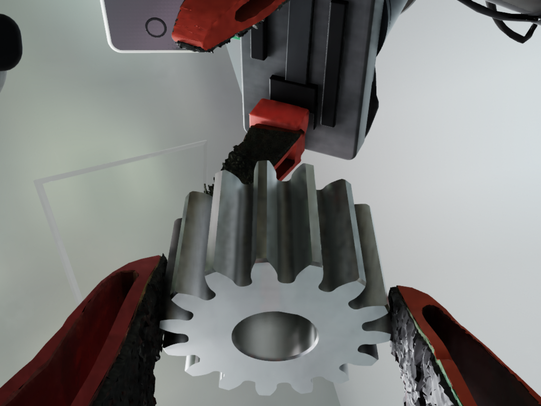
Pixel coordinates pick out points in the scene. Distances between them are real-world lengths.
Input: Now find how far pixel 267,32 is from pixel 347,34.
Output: approx. 3.1 cm
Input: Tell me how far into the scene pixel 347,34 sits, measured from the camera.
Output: approx. 20.5 cm
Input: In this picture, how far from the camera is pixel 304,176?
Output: approx. 10.6 cm
